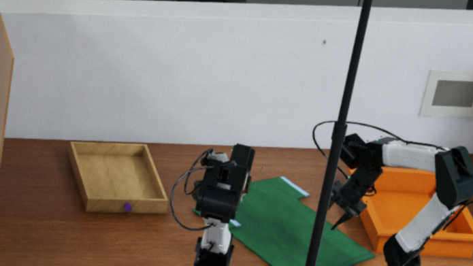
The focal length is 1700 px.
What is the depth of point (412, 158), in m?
4.062
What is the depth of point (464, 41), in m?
4.822
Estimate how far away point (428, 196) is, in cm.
473.5
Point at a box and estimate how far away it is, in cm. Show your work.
Location: (108, 186)
Edge pixels: (75, 176), (159, 178)
Span in pixels = √((159 - 75)² + (178 - 176)²) = 84 px
Actual span ≈ 22.3 cm
Depth = focal length × actual span / span in pixels = 1700 × 22.3 / 84 = 451.3 cm
